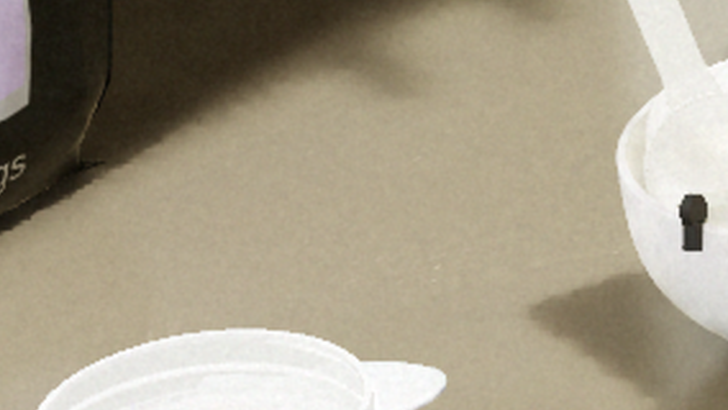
Query: what depth is the spot at pixel (273, 216) at
(in metres)
Result: 1.51 m, roughly.
Query: Give me the range from the camera to the spot at pixel (326, 75). (in metres)
Result: Around 1.62 m.
Query: Between the spot at pixel (132, 42) and the white plastic scoop at (698, 134), what's closest to the camera?
Result: the white plastic scoop at (698, 134)
Query: i need the depth for the spot at pixel (216, 193)
(in metres)
Result: Somewhere near 1.53 m.
Query: Tell me the distance from the camera to the spot at pixel (478, 116). (in metres)
Result: That's 1.57 m.
